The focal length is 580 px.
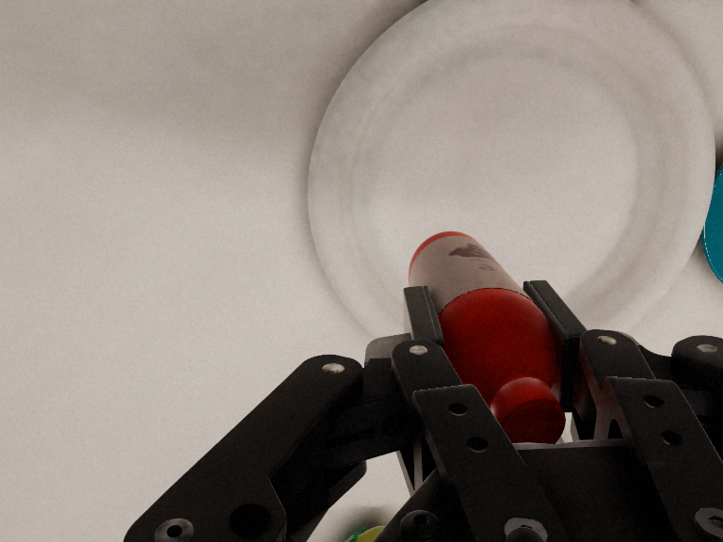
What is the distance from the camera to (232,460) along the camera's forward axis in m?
0.10

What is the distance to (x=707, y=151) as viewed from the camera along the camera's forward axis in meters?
0.24

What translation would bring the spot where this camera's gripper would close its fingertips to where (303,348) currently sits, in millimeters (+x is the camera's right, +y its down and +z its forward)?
(-64, 28, 122)

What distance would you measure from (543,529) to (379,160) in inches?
8.06

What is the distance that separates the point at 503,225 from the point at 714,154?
94 millimetres

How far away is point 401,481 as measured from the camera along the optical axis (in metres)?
0.32

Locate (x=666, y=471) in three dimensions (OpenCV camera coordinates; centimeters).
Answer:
(4.4, 2.9, 8.3)

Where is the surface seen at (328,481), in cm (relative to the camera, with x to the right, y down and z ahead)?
(-0.7, 4.4, 12.2)

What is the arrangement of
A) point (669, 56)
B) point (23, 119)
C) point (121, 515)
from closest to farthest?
point (669, 56) < point (23, 119) < point (121, 515)

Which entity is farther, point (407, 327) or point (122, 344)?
point (122, 344)

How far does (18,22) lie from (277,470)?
0.24m

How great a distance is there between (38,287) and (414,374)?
23.4 cm

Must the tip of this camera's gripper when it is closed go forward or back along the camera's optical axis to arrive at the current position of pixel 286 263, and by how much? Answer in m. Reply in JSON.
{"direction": "forward", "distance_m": 0.107}

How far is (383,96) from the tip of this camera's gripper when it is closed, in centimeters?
11.2

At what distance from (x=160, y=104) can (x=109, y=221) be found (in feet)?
0.20

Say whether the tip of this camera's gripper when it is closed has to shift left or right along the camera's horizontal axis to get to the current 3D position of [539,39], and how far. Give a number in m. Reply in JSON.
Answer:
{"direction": "right", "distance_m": 0.040}

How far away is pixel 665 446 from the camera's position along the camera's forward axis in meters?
0.09

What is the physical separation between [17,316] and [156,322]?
66mm

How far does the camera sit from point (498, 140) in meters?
0.26

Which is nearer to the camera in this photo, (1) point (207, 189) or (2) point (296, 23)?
(2) point (296, 23)

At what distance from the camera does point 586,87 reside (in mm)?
250

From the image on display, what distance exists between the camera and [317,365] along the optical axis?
12.5 centimetres

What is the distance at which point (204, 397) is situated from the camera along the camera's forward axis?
0.30 meters

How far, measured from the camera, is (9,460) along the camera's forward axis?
0.32 metres

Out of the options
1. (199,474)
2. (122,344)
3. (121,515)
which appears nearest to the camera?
(199,474)

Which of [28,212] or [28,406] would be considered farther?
[28,406]

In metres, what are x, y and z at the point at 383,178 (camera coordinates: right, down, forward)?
(0.010, -0.042, 0.264)
